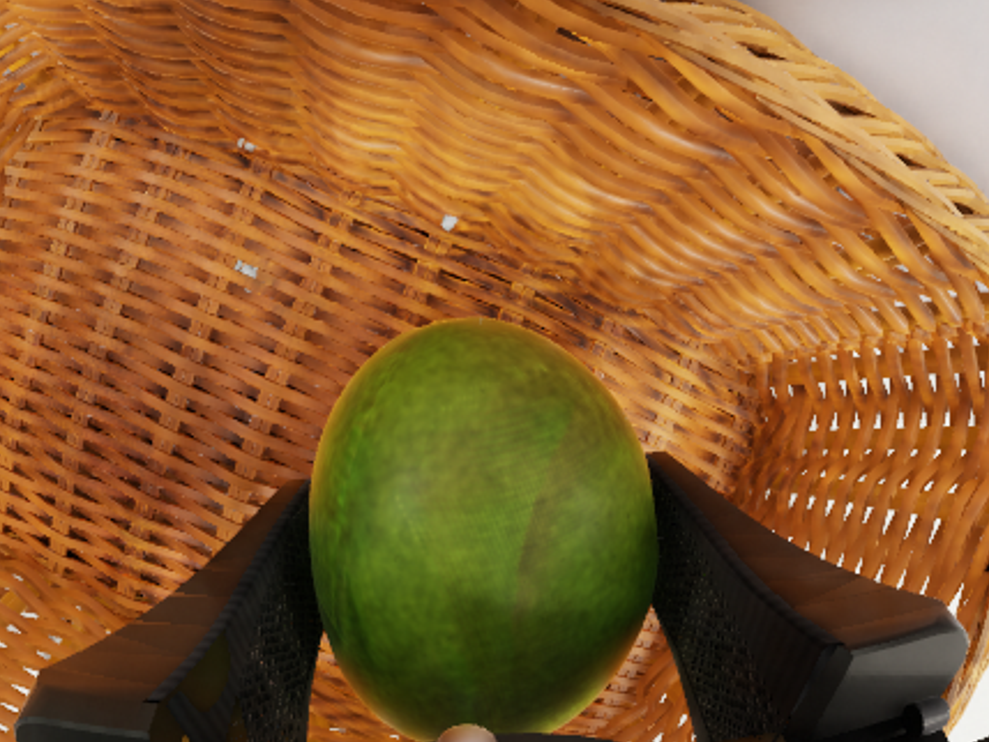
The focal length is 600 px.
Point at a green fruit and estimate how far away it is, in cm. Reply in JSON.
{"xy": [487, 510], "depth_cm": 8.2}
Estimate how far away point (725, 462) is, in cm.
15.9
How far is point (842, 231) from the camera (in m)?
0.09
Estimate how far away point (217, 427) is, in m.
0.13
